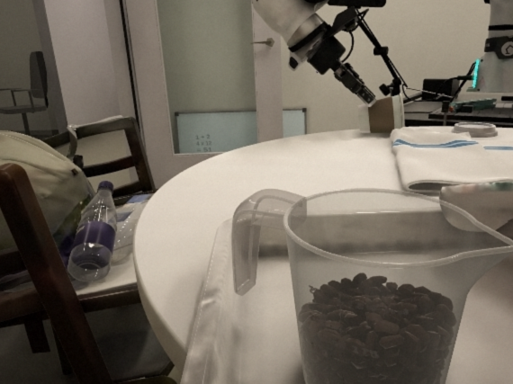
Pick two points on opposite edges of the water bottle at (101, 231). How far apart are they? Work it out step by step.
Actual span: about 6.2 cm
Endpoints: (77, 228), (115, 234)
Apparent span = sqrt((115 - 77)^2 + (234 - 228)^2) = 38 px
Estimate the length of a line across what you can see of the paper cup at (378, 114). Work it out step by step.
Actual span: about 9.3 cm
Endpoints: (358, 116), (403, 112)
Apparent span = sqrt((403 - 358)^2 + (116 - 112)^2) = 45 px
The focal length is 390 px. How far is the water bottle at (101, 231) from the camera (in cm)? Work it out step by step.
Depth = focal length * actual span / apparent span = 390 * 6.2 / 38 = 63.6 cm
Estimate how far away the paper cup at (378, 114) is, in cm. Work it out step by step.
Depth = focal length * actual span / apparent span = 390 * 9.3 / 45 = 80.6 cm
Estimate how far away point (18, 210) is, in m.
0.449
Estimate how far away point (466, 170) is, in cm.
53.2
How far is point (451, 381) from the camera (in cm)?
19.3
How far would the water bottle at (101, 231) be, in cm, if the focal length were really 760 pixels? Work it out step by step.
Depth = focal length * actual span / apparent span = 760 * 6.2 / 38 = 124.0 cm
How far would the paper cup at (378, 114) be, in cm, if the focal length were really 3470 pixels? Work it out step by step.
Depth = focal length * actual span / apparent span = 3470 * 9.3 / 45 = 717.1 cm
